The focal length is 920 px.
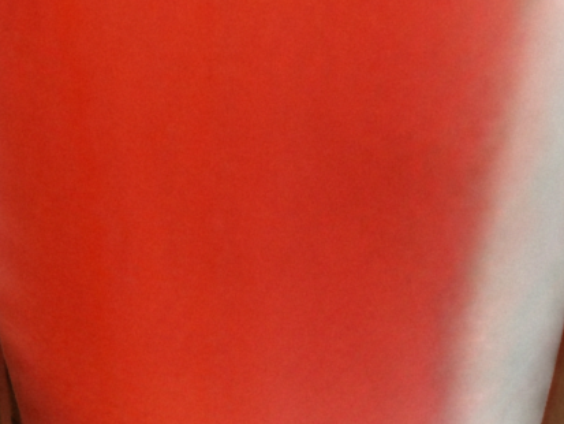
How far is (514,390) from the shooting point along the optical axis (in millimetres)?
61

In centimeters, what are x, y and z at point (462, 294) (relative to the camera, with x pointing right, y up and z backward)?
(1.0, -0.5, -5.2)

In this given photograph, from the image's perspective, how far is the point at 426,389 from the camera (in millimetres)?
57

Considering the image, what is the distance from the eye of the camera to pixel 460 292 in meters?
0.05

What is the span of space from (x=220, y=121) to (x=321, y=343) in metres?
0.02

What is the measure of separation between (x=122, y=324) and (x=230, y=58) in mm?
20

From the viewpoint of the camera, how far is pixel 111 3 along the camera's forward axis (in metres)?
0.04

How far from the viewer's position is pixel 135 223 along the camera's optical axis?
0.05m

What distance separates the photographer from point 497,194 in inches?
1.85

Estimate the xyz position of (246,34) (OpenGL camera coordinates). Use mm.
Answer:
(-2, 7, -39)

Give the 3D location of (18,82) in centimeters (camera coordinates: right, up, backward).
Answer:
(-1.2, 0.6, -4.3)

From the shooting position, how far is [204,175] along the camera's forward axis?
0.04 metres

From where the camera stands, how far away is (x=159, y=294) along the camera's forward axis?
0.05 m

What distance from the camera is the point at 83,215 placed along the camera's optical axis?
48mm
